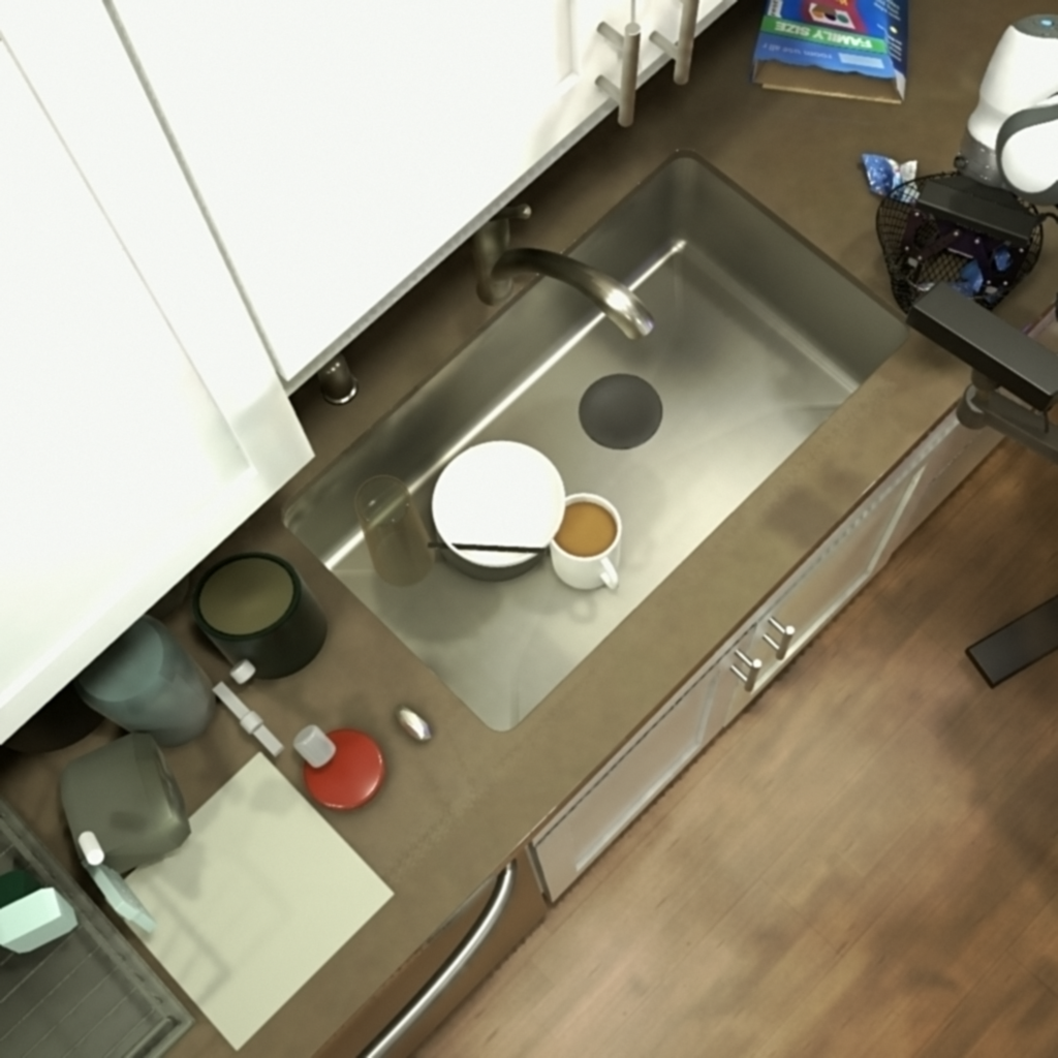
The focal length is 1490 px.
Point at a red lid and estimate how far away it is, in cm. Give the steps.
Location: (350, 768)
Opposite edges: (320, 802), (371, 738)
Apparent span = √((371 − 320)² + (802 − 738)²) = 82 px
True span ≈ 8.7 cm
Depth = focal length × true span ÷ apparent span = 1490 × 8.7 ÷ 82 = 158.1 cm
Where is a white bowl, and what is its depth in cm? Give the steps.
Location: (524, 492)
Opposite edges: (436, 483), (560, 524)
Apparent span = √((560 − 436)² + (524 − 483)²) = 131 px
True span ≈ 16.3 cm
Depth = focal length × true span ÷ apparent span = 1490 × 16.3 ÷ 131 = 185.4 cm
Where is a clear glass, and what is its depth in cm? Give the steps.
Location: (390, 526)
Opposite edges: (365, 540), (421, 521)
Apparent span = √((421 − 365)² + (540 − 521)²) = 59 px
True span ≈ 7.2 cm
Depth = focal length × true span ÷ apparent span = 1490 × 7.2 ÷ 59 = 181.8 cm
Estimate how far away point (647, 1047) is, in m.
2.381
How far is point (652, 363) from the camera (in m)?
2.039
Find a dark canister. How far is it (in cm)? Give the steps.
Location: (258, 592)
Opposite edges: (220, 649), (302, 579)
Apparent span = √((302 − 220)² + (649 − 579)²) = 108 px
True span ≈ 12.1 cm
Depth = focal length × true span ÷ apparent span = 1490 × 12.1 ÷ 108 = 166.9 cm
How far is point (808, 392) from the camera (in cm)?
201.0
